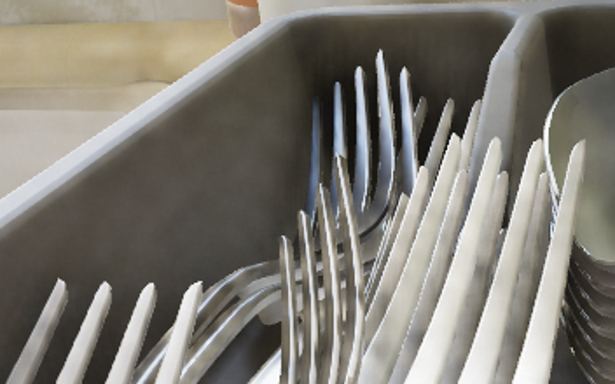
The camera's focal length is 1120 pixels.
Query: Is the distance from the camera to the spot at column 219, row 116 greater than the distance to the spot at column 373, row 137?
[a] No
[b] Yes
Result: a
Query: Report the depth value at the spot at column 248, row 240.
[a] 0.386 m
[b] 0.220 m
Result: b
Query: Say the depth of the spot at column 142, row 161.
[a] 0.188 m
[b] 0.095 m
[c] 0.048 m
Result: a
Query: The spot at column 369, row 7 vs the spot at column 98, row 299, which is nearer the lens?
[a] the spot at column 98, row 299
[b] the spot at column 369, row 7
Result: a
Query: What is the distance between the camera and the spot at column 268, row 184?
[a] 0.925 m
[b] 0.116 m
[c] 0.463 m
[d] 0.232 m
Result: d
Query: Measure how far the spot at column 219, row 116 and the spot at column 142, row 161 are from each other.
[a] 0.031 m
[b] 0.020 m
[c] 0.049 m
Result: a
